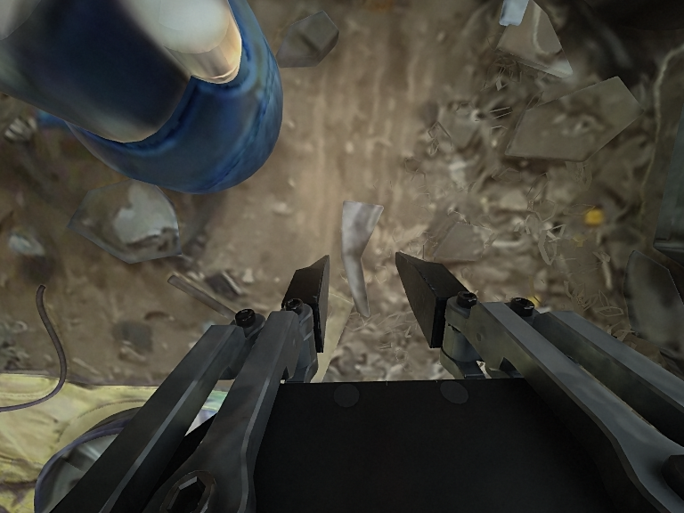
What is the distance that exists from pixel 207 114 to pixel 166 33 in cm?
2.9

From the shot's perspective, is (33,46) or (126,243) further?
(126,243)

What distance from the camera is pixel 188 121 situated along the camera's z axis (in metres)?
0.094

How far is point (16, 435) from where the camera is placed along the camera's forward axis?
0.617 ft

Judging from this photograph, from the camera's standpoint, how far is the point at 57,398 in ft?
0.604

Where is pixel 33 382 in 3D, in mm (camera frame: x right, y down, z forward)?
(-240, 98, 183)

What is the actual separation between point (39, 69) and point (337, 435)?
0.342 ft

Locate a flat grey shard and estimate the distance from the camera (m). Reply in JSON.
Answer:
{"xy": [106, 220], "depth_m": 0.138}

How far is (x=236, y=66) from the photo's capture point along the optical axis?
0.088 metres

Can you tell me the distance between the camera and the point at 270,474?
32 millimetres

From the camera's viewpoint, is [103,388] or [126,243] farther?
[103,388]

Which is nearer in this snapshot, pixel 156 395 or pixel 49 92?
pixel 156 395

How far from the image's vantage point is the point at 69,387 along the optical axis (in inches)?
7.21

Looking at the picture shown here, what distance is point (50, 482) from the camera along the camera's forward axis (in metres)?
0.169

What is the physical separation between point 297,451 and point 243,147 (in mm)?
120

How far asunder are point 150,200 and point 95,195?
2.8 centimetres

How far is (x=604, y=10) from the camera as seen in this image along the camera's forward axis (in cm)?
12.8

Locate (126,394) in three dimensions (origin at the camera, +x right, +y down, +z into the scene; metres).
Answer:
(-0.167, 0.107, 0.183)
